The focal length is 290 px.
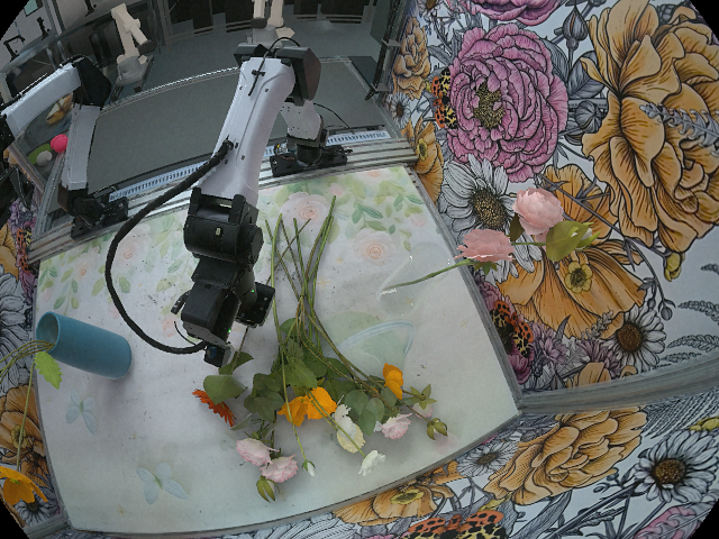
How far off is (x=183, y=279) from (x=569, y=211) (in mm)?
754

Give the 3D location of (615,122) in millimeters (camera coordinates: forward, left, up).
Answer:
(269, -366, 210)

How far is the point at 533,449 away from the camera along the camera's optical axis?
386 millimetres

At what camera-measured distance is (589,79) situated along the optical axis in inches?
10.90

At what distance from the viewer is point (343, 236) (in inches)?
25.75

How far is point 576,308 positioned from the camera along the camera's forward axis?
429 millimetres

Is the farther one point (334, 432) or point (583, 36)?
point (334, 432)

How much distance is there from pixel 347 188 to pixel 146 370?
62.3 centimetres

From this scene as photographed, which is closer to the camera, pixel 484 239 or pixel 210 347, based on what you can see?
pixel 484 239

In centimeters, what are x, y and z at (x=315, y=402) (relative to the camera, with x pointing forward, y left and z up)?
(44.9, 7.3, -22.0)

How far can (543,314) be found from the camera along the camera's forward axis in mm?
514

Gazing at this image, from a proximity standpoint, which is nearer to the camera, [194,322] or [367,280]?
[194,322]

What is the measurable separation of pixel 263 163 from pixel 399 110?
450 mm

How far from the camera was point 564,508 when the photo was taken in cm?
19.6

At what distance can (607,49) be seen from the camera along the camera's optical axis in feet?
0.73

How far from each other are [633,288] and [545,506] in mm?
336

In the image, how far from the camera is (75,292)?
0.47 meters
